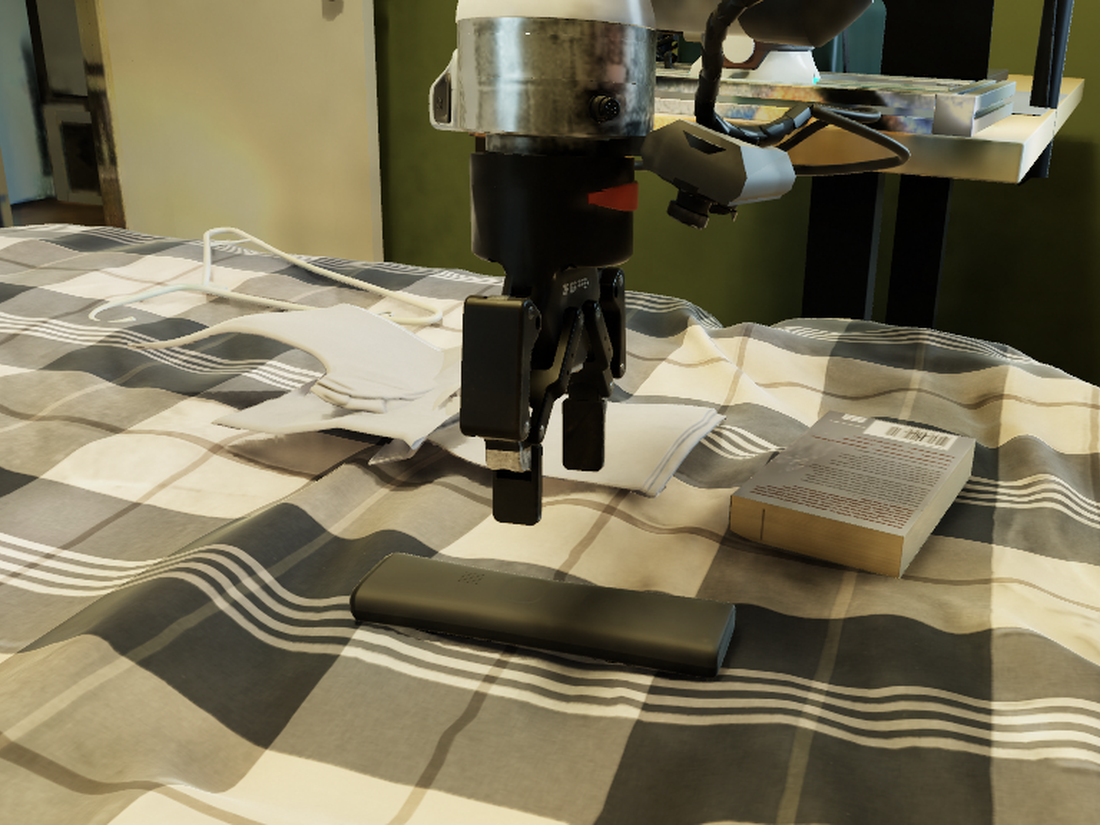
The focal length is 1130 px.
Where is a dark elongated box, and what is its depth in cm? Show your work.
Position in the image: (579, 606)
Edges: (355, 585), (728, 641)
Apparent size = sqrt((728 - 355)**2 + (641 - 585)**2) = 377 px
Physical size ~ 18.8 cm
Depth = focal length * physical size / apparent size = 1130 * 18.8 / 377 = 56.4 cm
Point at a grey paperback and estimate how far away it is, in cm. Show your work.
Position in the image: (804, 507)
Edges: (756, 472), (946, 510)
Apparent size = sqrt((946 - 756)**2 + (510 - 472)**2) = 194 px
Physical size ~ 12.0 cm
Depth = focal length * physical size / apparent size = 1130 * 12.0 / 194 = 69.9 cm
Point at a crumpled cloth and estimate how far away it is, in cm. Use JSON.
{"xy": [387, 377], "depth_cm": 78.0}
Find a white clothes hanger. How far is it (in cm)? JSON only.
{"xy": [426, 307], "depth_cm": 106.3}
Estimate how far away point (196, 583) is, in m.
0.57
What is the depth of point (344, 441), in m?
0.81
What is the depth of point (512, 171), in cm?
48.1
